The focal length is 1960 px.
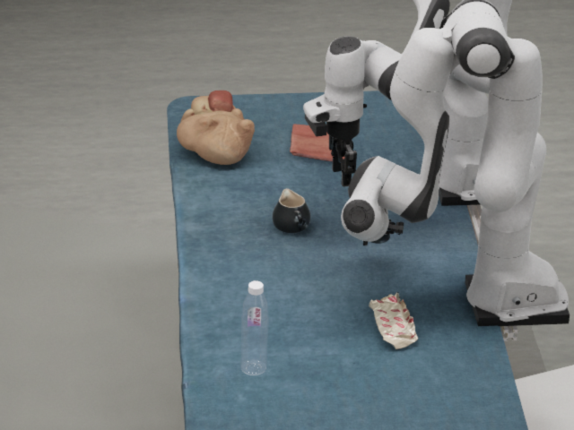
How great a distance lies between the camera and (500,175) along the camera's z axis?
13.376 ft

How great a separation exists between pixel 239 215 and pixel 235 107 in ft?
1.288

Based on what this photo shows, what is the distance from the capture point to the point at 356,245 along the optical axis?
14.962 ft

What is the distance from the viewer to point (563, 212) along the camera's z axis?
610.6 cm

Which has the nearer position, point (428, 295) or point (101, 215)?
point (428, 295)

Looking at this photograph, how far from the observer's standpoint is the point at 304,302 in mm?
4361

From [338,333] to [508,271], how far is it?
0.394 meters

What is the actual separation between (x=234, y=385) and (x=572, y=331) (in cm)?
173.7

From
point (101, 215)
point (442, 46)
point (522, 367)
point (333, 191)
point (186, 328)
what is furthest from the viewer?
point (101, 215)

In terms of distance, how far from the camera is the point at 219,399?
4057mm

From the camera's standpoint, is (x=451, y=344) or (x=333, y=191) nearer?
(x=451, y=344)

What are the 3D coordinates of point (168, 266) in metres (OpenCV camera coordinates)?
(-0.352, 0.153, 5.804)

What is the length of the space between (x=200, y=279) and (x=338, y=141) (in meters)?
0.442

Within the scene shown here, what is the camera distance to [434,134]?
4.073 meters

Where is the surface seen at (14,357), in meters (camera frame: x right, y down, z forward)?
(-0.751, 0.395, 5.404)

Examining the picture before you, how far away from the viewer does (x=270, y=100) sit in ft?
16.874

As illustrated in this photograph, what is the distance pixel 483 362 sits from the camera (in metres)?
4.185
